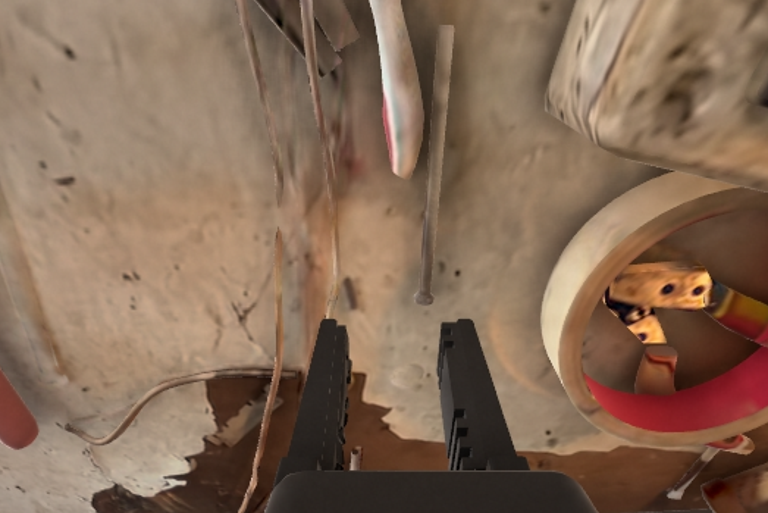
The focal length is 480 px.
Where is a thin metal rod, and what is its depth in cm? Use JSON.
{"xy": [426, 287], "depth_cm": 15.7}
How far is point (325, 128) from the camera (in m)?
0.132
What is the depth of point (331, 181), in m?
0.143
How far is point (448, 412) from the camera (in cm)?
9.7
